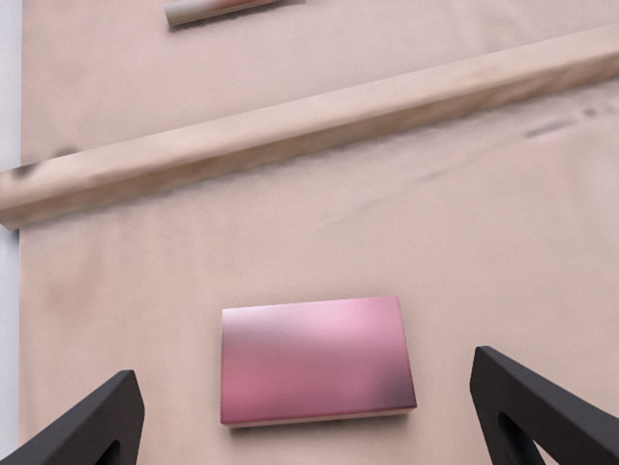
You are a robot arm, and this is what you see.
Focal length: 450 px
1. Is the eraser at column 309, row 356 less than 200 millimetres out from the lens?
yes
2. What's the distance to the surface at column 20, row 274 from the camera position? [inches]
Roughly 6.6 inches from the viewpoint.
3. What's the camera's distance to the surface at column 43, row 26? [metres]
The depth is 0.234 metres.
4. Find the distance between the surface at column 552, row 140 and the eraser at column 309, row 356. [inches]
Best guess: 5.6 inches.
